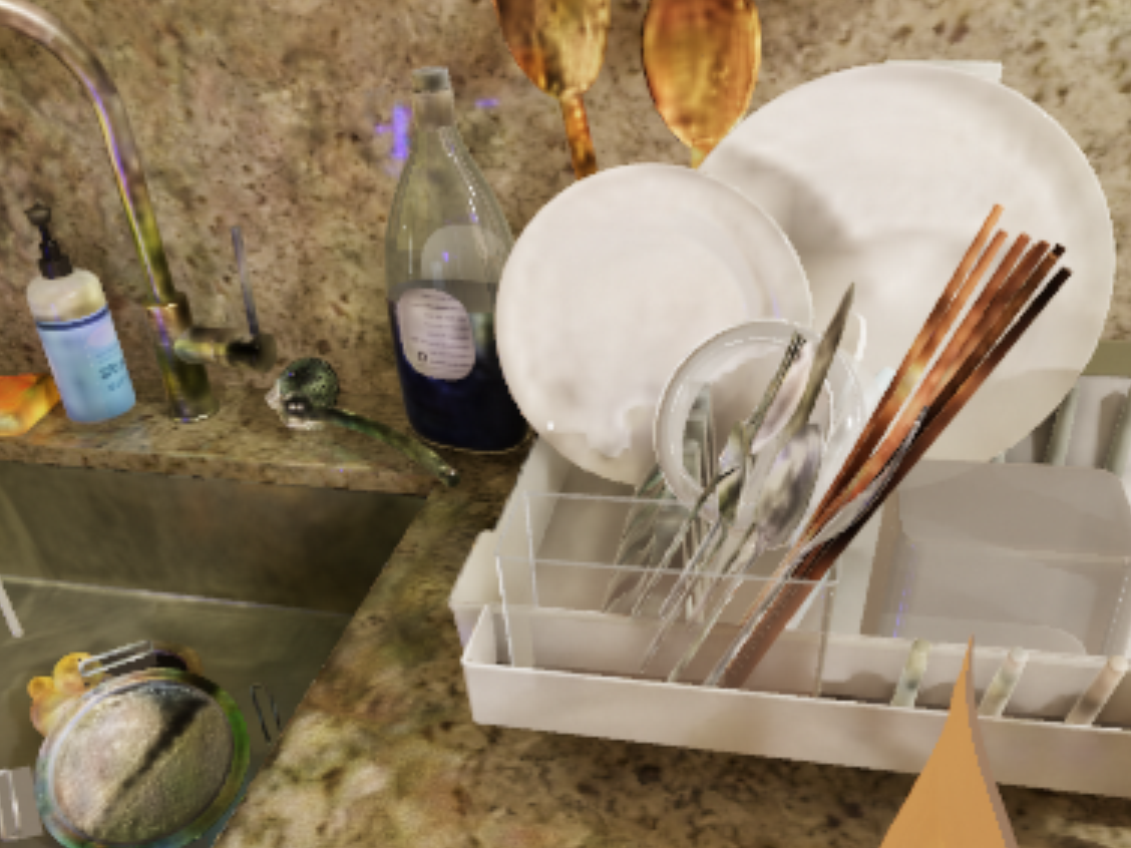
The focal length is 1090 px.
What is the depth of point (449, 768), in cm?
59.0
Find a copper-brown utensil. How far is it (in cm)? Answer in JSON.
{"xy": [885, 449], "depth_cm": 42.5}
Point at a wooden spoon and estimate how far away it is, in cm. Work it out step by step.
Pixel: (714, 40)
Endpoints: (643, 66), (757, 66)
Size in pixels = 757 - 643 = 114 px
True size ≈ 6.9 cm
Distance from the camera = focal length × true size / size in pixels = 1090 × 6.9 / 114 = 66.0 cm
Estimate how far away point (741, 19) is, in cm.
64.2
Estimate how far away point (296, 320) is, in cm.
94.4
